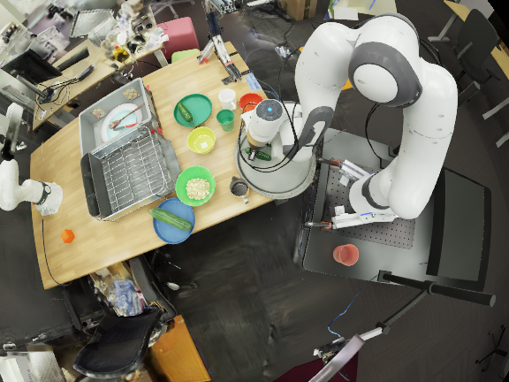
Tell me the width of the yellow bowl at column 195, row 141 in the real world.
Close to 4.7 inches.
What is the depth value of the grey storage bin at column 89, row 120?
The depth is 40.7 inches.
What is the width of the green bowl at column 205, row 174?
roughly 6.1 inches
